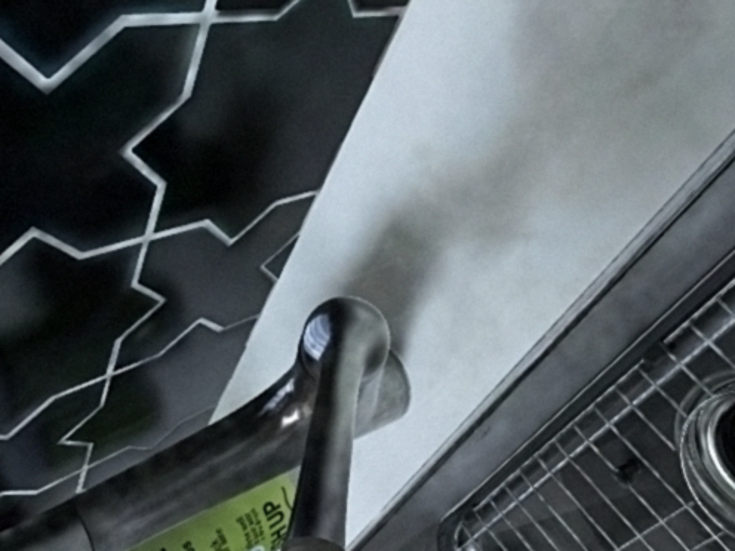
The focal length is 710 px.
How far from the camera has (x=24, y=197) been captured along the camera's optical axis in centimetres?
24.1

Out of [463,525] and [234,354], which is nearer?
[234,354]

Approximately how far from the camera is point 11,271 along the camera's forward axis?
26.4cm

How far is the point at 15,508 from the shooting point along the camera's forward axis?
1.379 feet

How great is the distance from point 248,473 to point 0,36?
7.85 inches

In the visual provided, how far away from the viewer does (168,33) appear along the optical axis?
230 mm

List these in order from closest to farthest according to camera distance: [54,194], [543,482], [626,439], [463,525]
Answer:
[54,194] < [626,439] < [543,482] < [463,525]

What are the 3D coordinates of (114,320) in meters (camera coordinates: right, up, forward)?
(-0.123, -0.022, 0.338)

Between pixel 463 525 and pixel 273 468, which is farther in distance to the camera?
pixel 463 525

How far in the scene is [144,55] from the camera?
230 millimetres

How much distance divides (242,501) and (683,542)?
0.340 meters

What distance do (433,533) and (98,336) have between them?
47.1cm

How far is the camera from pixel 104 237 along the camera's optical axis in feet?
0.939

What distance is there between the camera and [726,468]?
542 mm

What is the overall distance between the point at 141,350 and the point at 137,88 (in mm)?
179

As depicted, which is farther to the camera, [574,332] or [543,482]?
[543,482]

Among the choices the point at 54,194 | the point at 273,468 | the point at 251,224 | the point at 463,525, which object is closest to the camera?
the point at 54,194

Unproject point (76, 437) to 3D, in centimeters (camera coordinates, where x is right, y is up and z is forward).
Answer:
(-16.9, -9.4, 40.3)

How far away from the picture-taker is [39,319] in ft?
0.976

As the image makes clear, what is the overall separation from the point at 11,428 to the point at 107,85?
206 millimetres

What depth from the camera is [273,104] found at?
0.968 ft

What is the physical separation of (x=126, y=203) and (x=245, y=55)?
0.248 ft

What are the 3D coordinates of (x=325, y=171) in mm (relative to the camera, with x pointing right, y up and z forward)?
(-22, 54, 365)
